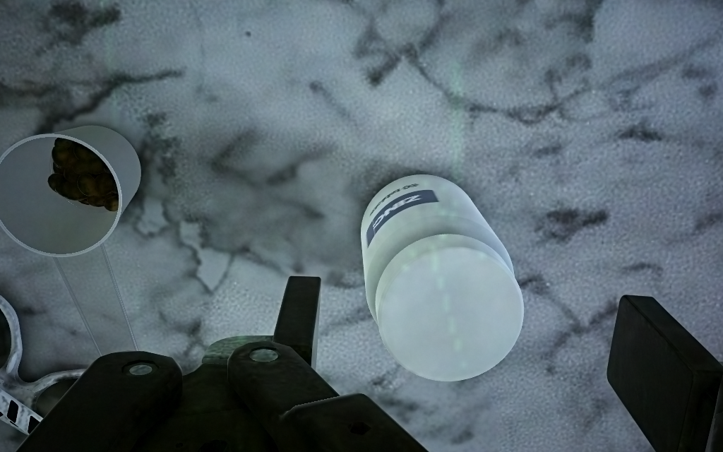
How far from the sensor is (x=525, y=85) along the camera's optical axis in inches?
12.19

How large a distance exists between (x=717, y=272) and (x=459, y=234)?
16.3cm

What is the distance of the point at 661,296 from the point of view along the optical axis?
0.34m

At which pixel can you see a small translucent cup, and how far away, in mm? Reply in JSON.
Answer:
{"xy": [51, 181], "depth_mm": 304}

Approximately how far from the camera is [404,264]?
0.749 feet

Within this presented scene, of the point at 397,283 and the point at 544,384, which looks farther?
the point at 544,384

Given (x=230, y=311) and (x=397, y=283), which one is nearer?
(x=397, y=283)

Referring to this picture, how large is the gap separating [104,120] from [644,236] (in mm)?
240

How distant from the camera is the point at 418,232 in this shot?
24.7cm

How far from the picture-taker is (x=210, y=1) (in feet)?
0.97

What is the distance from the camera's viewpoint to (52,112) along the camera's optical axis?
30.6 cm

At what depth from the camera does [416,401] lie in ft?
1.15

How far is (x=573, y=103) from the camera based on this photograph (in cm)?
31.2

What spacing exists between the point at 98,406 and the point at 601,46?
26.5 cm

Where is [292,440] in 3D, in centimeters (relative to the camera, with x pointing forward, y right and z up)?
(9.7, -0.9, -2.8)

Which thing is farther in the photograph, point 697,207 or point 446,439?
point 446,439

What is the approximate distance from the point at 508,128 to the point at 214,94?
12.5cm

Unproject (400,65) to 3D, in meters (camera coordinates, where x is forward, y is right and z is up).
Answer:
(0.306, 0.016, 0.067)
